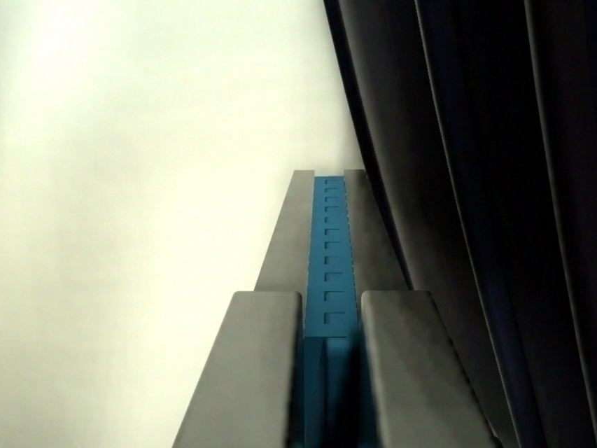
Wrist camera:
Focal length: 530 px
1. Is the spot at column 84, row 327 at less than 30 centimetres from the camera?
yes
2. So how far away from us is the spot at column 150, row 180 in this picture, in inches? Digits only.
4
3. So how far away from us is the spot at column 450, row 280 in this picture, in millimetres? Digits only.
88
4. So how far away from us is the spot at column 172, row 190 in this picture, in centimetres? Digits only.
11
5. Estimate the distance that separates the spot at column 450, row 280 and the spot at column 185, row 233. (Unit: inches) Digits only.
2
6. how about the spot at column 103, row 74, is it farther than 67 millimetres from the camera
yes
